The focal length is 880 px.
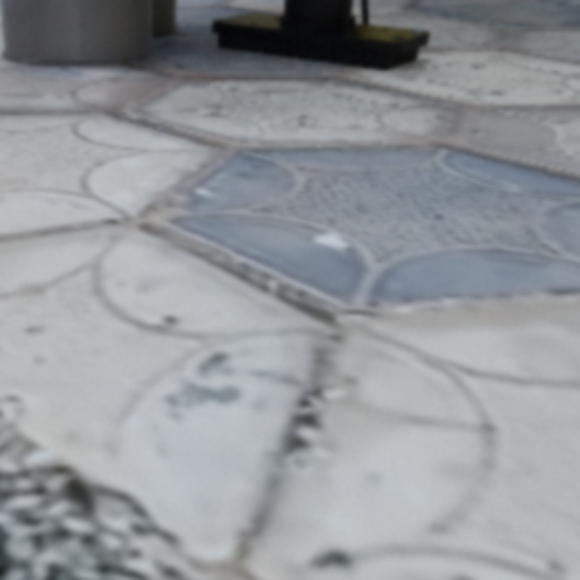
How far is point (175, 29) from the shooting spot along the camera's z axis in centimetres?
97.8

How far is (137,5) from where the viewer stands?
0.80m

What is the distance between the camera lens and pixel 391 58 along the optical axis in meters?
0.83

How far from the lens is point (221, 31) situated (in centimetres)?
89.7

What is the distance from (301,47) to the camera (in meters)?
0.86

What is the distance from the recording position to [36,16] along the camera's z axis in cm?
76.4

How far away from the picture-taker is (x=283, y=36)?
864 millimetres
